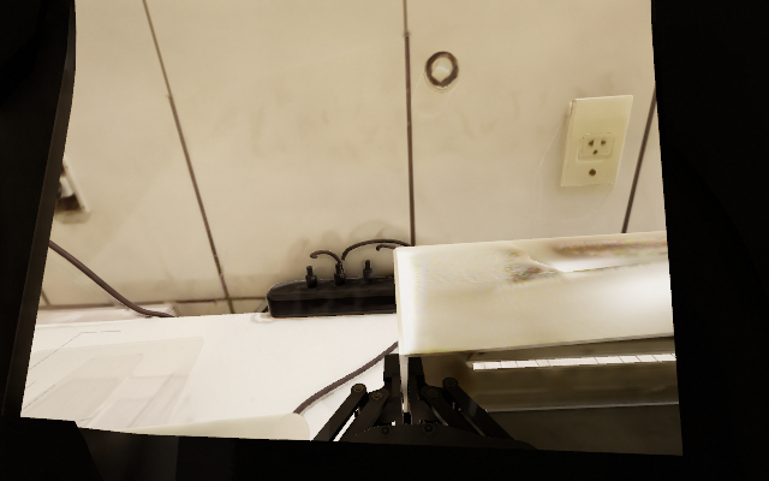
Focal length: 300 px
sideways + vertical offset from gripper axis to the black cord at column 329, row 389
Give it in centimetres.
Left: 7.0 centimetres, down: 13.2 centimetres.
What's the approach distance from the fingertips to the black cord at column 329, row 389? Give it in centimetres.
10.7 centimetres.
In this picture, the black power strip at column 317, row 302 is left of the gripper or right?
Left.
